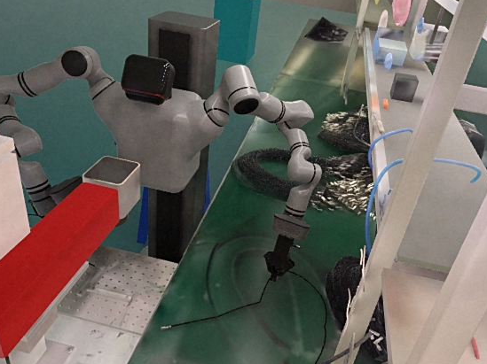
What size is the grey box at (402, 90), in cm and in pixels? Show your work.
Real size ≈ 9.2 cm
Edge pixels: (400, 100), (407, 74)
Apparent size = √((407 − 400)² + (100 − 74)²) = 27 px
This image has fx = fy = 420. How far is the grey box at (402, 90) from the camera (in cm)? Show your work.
Depth = focal length × real size / apparent size = 420 × 9.2 / 27 = 143.1 cm
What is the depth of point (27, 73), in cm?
112.4
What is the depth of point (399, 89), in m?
1.46
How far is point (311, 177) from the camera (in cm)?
114.7
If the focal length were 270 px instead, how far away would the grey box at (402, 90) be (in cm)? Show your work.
Depth = focal length × real size / apparent size = 270 × 9.2 / 27 = 92.0 cm
